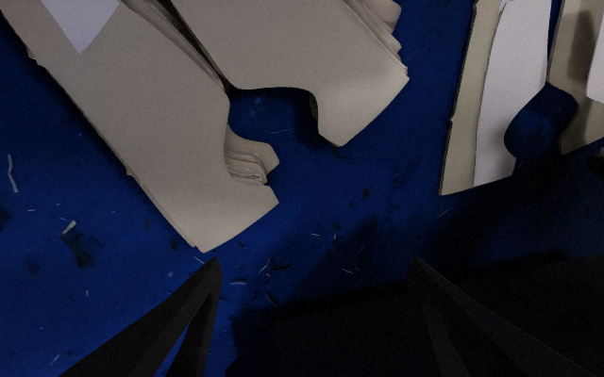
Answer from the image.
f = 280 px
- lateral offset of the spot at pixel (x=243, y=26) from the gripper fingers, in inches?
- Just about 1.9 inches to the left.
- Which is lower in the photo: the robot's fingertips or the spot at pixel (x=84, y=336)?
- The spot at pixel (x=84, y=336) is lower in the photo.
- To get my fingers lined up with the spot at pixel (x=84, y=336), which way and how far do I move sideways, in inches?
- Best guess: 9.9 inches to the left.
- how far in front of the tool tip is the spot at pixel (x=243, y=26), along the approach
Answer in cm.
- Approximately 14.5 centimeters.
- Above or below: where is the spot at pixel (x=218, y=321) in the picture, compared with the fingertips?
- The spot at pixel (x=218, y=321) appears below the fingertips in the picture.
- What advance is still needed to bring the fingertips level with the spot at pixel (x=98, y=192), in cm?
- That'd be 12.0 centimeters.
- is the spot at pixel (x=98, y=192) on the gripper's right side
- no
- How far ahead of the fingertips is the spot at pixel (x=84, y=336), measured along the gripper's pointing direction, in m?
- Something like 0.084 meters.
